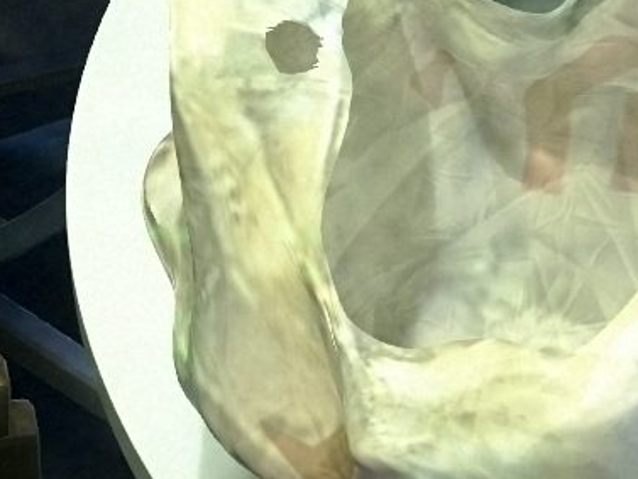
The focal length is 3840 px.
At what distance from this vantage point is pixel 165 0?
1880mm

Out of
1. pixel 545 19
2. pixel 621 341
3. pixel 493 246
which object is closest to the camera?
pixel 621 341

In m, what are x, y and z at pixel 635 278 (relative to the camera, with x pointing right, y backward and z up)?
(0.139, -1.682, -0.017)

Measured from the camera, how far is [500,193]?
1.674 meters

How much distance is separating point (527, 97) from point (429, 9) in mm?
57

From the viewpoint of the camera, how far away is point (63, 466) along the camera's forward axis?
270.7 cm

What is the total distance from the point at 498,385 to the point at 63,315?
4.737 feet

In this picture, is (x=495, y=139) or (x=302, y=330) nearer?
(x=302, y=330)

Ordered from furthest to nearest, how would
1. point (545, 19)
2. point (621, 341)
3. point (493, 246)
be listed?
point (493, 246) > point (545, 19) > point (621, 341)

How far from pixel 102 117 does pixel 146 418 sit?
0.207 meters

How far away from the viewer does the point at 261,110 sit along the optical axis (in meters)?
1.450

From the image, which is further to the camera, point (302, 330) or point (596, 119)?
point (596, 119)

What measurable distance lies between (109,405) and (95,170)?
0.151m

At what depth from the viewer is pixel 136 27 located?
6.116ft

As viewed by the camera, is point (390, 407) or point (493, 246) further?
point (493, 246)

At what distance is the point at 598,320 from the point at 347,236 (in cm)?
11.9

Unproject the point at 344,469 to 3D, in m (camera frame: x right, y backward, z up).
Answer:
(0.010, -1.455, -0.087)

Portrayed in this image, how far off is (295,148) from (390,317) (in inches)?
9.63

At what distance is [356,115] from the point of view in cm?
164.3

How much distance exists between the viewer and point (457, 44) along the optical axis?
5.242ft

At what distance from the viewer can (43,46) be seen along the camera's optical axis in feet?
10.081

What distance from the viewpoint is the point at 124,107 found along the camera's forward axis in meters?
1.818

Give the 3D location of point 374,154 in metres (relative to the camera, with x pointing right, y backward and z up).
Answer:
(0.024, -1.653, 0.036)
